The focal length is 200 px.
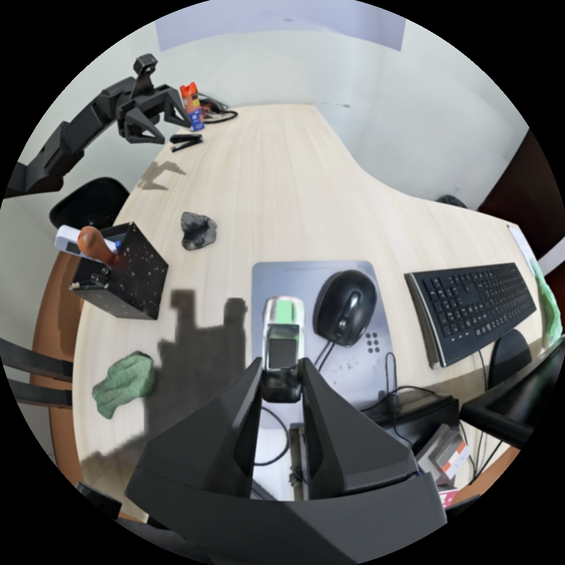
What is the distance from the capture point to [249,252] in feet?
0.951

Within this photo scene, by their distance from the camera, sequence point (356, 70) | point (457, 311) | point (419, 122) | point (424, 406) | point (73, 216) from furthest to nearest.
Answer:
point (419, 122) > point (356, 70) > point (73, 216) > point (457, 311) > point (424, 406)

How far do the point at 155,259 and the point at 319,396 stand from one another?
0.896ft

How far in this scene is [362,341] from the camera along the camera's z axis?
22.7cm

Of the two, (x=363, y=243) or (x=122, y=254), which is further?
(x=363, y=243)

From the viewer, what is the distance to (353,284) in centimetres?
22.7

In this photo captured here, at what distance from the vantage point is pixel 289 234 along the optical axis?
0.305 meters

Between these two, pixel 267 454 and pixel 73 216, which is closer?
pixel 267 454

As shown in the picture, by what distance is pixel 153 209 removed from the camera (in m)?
0.348

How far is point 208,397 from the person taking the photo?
0.656 feet

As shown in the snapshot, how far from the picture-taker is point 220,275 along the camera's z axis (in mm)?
274

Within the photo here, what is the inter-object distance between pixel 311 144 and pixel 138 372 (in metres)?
0.621

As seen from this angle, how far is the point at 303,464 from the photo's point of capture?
15.0cm

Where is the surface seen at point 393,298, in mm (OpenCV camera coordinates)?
(158, 22, 255)

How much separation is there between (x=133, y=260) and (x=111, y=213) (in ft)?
1.600

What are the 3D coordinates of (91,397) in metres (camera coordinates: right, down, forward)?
(-0.304, 0.184, 0.178)

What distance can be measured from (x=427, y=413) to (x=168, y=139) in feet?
4.486
